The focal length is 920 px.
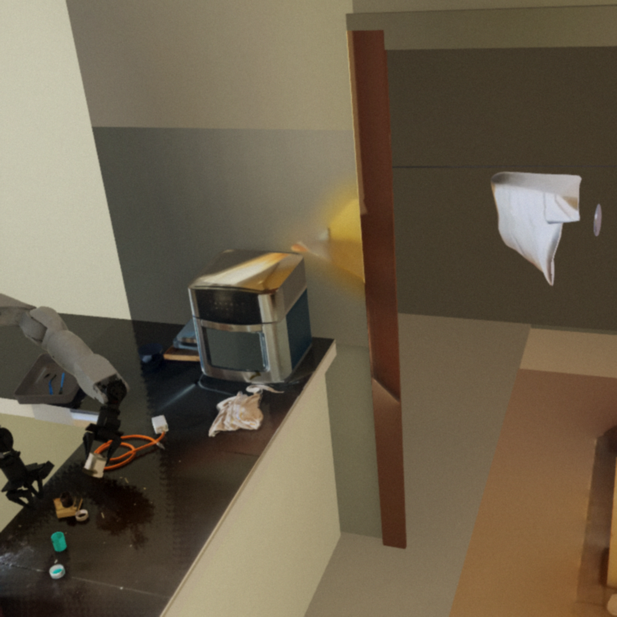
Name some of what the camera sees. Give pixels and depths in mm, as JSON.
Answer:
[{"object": "grey plastic tray", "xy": [27, 386], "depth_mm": 3311}, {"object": "blue round container", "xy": [152, 354], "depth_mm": 3441}, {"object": "wooden board", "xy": [188, 357], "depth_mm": 3378}, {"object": "beige rag", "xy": [246, 414], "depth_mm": 3015}, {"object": "orange cable", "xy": [131, 457], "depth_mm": 2869}, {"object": "pipe fitting", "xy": [95, 469], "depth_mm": 2663}]

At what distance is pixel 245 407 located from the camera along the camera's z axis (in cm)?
304.6

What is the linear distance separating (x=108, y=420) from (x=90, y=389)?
191 mm

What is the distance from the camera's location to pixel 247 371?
3.164m

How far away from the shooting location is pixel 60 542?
98.97 inches

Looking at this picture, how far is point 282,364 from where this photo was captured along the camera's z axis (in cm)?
313.7

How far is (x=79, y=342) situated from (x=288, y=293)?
702mm

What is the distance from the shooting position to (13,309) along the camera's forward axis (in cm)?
300.5

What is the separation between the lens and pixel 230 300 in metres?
3.044

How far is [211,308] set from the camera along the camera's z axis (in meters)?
3.090

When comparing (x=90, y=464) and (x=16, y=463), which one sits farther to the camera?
(x=90, y=464)

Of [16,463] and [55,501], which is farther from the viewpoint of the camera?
[55,501]

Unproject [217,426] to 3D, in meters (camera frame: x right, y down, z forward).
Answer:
(-0.294, 0.379, 2.975)

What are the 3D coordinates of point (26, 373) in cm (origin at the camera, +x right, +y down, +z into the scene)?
(-101.7, 23.3, 333.3)

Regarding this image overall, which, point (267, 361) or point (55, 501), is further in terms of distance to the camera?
point (267, 361)

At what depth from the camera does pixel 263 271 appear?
311.8 cm

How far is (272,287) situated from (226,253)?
13.03 inches

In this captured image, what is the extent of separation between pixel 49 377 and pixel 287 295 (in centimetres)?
95.6
